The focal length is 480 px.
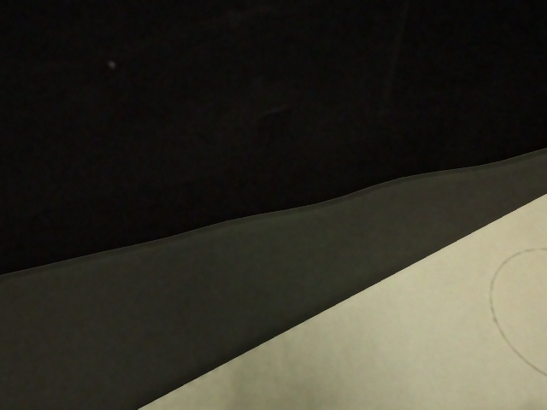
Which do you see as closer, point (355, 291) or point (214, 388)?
point (214, 388)

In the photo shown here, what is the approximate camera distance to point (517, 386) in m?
0.188

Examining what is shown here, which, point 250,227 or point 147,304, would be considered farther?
point 250,227

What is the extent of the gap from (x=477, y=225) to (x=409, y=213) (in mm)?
32

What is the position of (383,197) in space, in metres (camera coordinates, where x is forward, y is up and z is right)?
(0.240, 0.004, 0.055)

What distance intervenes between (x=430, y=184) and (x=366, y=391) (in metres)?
0.109

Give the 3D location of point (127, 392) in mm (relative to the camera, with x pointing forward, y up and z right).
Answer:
(194, -76, -59)

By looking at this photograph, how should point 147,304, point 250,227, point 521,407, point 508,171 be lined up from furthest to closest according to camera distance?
point 508,171 → point 250,227 → point 147,304 → point 521,407

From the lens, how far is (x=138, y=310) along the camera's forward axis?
210 mm

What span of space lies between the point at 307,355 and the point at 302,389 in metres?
0.013

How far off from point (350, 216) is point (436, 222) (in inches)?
1.60

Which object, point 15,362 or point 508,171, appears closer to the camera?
point 15,362

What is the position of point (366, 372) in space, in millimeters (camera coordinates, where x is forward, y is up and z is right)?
(191, -67, 37)

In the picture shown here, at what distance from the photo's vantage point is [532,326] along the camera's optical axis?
0.202 metres

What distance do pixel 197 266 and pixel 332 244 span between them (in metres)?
0.064

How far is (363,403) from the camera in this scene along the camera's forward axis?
0.185 metres

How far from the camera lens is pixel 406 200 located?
23.7cm

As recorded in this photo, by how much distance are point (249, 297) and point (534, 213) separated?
0.144 metres

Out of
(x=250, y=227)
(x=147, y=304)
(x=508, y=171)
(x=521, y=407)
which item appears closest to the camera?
(x=521, y=407)

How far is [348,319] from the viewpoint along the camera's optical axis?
20.4 cm

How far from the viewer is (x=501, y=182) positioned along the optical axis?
0.247 m

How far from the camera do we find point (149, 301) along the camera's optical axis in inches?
8.34

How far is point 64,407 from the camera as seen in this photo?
0.191 metres
